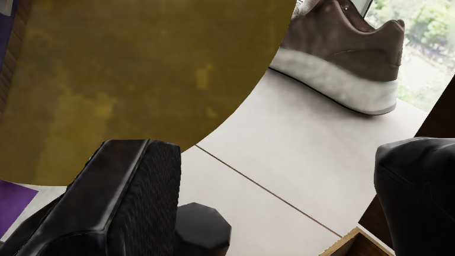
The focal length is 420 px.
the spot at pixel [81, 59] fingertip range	11 cm.
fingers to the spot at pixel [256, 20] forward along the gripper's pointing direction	9 cm.
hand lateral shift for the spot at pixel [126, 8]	5 cm to the left.
